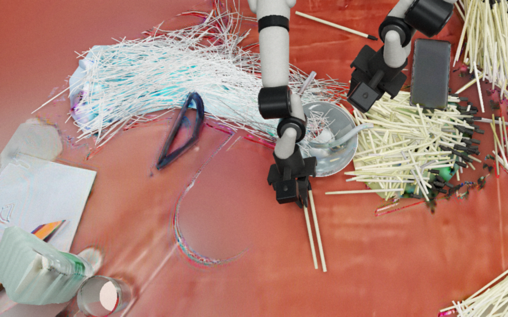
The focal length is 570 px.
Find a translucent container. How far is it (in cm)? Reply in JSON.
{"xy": [29, 274], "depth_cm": 107.7}
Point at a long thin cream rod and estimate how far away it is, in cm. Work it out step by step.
Location: (359, 33)
Opposite edges: (295, 12), (377, 39)
Apparent size = sqrt((377 - 295)^2 + (39 - 12)^2) = 86 px
Actual size: about 20.5 cm
Depth = focal length * actual size / apparent size = 570 * 20.5 / 86 = 135.9 cm
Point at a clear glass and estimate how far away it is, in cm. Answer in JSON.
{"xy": [96, 301], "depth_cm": 125.7}
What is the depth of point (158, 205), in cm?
131.1
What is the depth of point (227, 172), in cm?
130.7
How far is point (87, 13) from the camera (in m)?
1.433
